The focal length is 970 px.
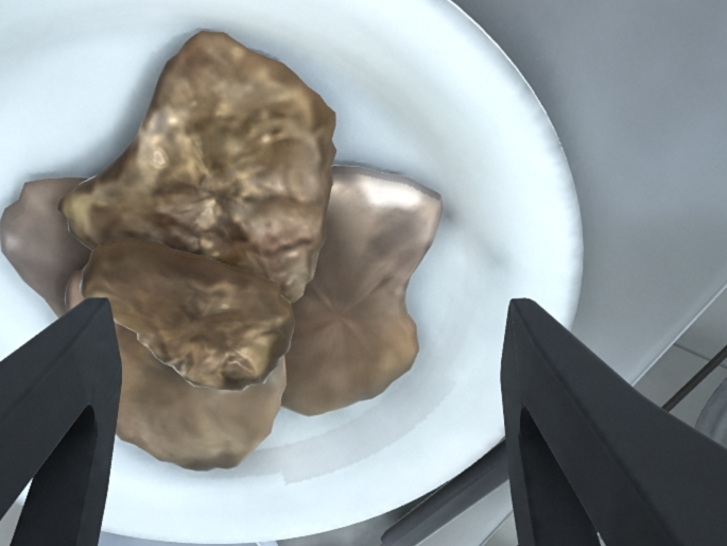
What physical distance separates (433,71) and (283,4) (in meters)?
0.041

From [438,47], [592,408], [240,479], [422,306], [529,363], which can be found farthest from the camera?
[240,479]

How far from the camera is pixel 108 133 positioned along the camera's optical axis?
0.894 ft

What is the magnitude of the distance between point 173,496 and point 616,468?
0.939 ft

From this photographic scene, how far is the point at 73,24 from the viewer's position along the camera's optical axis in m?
0.244

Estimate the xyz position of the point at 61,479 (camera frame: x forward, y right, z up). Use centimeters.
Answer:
(11.7, -3.7, -2.5)

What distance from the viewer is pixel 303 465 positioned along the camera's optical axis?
34.4cm

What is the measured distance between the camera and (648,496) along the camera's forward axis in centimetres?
7.7

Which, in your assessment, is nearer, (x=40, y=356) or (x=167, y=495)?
(x=40, y=356)

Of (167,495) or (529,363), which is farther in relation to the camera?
(167,495)

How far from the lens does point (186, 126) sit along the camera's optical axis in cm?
25.6

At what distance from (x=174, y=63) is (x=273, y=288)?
0.224 feet

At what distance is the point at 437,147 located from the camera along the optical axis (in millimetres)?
265

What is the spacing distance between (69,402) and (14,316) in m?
0.220

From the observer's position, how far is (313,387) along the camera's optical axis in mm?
324

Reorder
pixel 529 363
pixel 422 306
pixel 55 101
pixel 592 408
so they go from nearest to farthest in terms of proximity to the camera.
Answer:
pixel 592 408 < pixel 529 363 < pixel 55 101 < pixel 422 306

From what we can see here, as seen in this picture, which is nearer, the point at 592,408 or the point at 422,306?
the point at 592,408

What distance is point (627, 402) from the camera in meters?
0.095

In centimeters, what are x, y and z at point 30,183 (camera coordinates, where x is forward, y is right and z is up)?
(27.6, -9.6, 2.6)

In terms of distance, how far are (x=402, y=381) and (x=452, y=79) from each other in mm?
119

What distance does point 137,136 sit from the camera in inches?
10.26

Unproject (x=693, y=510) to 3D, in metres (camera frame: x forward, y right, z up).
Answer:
(0.075, 0.026, -0.018)

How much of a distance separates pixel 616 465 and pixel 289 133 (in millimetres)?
187
